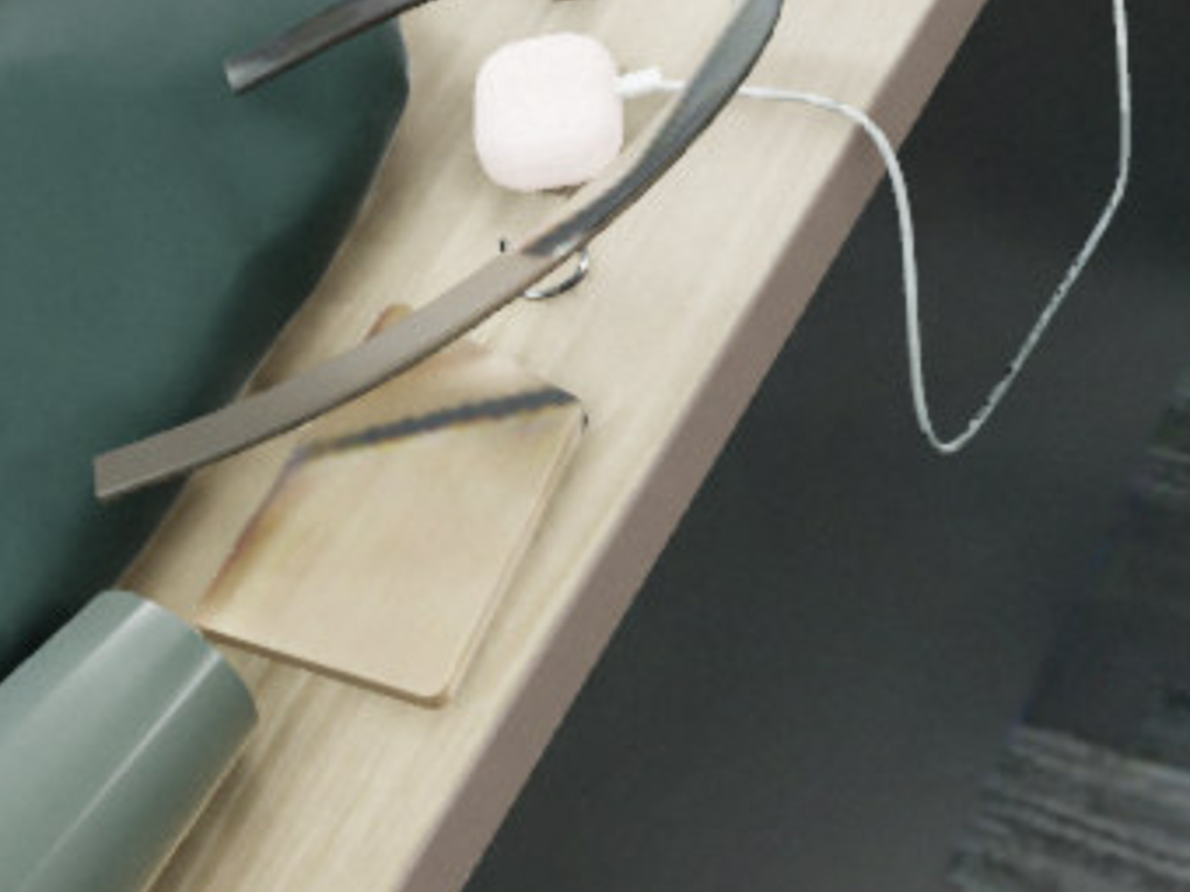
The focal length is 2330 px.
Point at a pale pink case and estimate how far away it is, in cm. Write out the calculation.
Location: (544, 96)
Edges: (476, 113), (622, 113)
Size in pixels = 622 - 476 = 146 px
Real size ≈ 4.7 cm
Distance = focal length × real size / size in pixels = 2330 × 4.7 / 146 = 75.0 cm
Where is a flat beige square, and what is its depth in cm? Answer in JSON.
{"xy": [390, 484], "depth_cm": 67.7}
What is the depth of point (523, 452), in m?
0.67
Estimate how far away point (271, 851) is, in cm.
61.8
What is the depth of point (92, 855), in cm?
57.5
